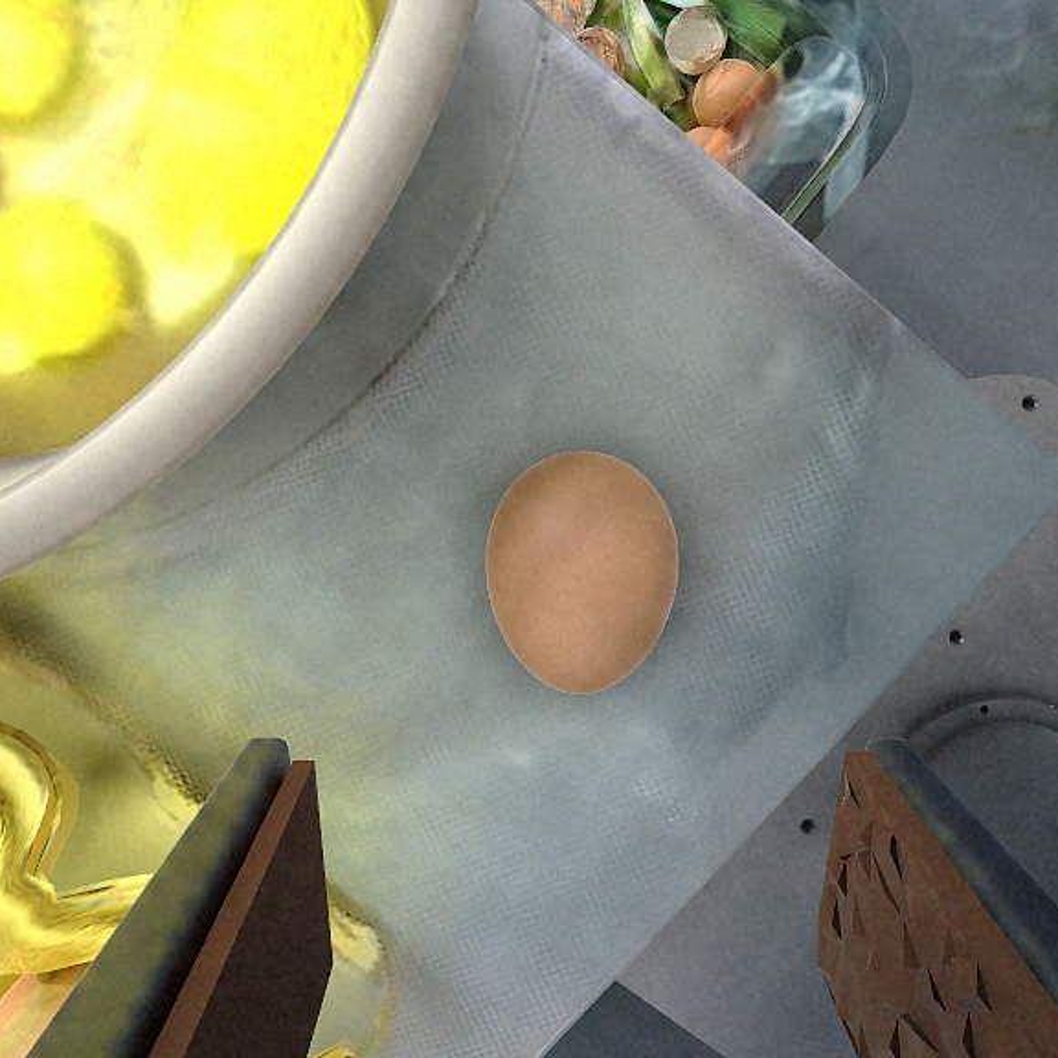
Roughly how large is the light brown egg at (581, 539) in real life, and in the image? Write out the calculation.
Real size ≈ 5.0 cm
Opposite edges: (581, 451), (581, 693)
Size in pixels = 693 - 451 = 242 px
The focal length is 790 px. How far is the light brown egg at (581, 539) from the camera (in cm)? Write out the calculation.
Depth = focal length × real size / size in pixels = 790 × 5.0 / 242 = 16.3 cm
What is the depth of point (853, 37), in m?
0.504
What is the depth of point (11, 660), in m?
0.202
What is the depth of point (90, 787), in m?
0.204
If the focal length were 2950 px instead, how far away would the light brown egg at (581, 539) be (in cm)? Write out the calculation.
Depth = focal length × real size / size in pixels = 2950 × 5.0 / 242 = 61.0 cm
